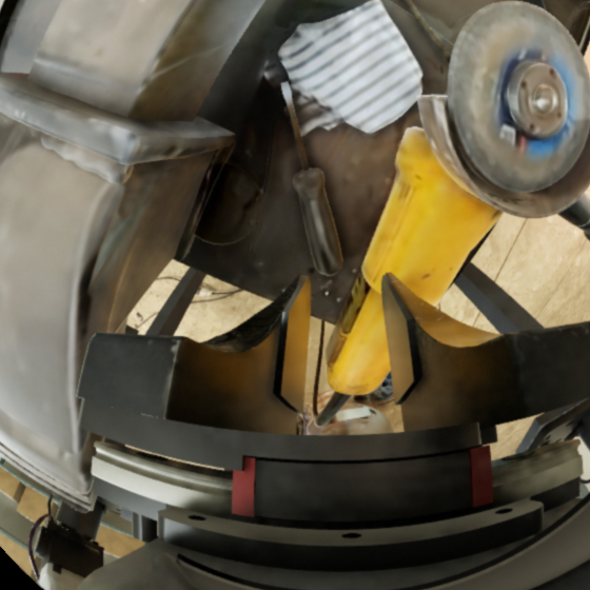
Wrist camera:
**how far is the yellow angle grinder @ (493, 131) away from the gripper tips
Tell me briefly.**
10 centimeters.

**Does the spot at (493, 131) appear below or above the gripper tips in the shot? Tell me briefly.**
The spot at (493, 131) appears above the gripper tips in the shot.

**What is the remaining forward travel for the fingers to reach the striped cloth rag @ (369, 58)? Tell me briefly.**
Estimated 12 centimeters.

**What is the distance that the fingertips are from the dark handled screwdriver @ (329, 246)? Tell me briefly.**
Around 6 centimeters to the dark handled screwdriver.

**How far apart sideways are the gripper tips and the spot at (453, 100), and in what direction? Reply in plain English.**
4 centimeters to the right to line up with the spot at (453, 100).

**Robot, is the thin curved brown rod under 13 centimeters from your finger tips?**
No.

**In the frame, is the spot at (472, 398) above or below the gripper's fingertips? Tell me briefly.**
The spot at (472, 398) appears below the gripper's fingertips in the frame.

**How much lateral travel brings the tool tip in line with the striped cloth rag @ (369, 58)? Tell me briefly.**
Something like 2 centimeters to the right.

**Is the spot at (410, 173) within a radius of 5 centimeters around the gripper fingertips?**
No.

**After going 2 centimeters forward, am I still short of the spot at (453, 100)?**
Yes.

